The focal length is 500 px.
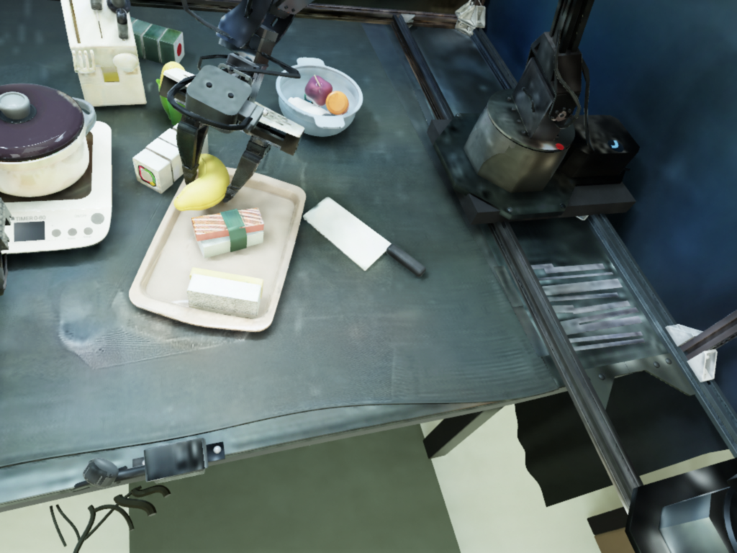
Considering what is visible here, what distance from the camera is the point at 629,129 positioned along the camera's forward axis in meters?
0.785

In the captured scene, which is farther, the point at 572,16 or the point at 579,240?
the point at 579,240

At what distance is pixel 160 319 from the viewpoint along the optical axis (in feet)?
1.701

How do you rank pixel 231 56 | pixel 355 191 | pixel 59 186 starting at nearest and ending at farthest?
pixel 231 56, pixel 59 186, pixel 355 191

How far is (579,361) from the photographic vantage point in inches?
22.82

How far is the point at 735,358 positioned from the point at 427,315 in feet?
1.227

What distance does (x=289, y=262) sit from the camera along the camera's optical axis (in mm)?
579

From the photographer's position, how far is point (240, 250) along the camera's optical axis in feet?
1.917

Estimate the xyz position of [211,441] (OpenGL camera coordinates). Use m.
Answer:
(-0.144, -0.152, -0.462)

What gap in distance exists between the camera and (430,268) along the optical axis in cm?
63.6

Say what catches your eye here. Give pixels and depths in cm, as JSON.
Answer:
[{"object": "white sushi slice", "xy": [176, 171], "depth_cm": 61.7}, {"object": "yellow banana", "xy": [210, 171], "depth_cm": 57.5}, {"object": "white pot", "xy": [55, 171], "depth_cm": 50.8}]

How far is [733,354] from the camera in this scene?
604mm

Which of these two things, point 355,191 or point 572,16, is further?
point 355,191

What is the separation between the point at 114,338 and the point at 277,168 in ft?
0.998

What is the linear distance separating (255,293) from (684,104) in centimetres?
60.9

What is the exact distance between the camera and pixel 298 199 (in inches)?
25.11

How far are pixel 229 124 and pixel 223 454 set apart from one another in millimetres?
299

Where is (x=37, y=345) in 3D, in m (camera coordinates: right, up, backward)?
(-0.315, -0.066, -0.476)
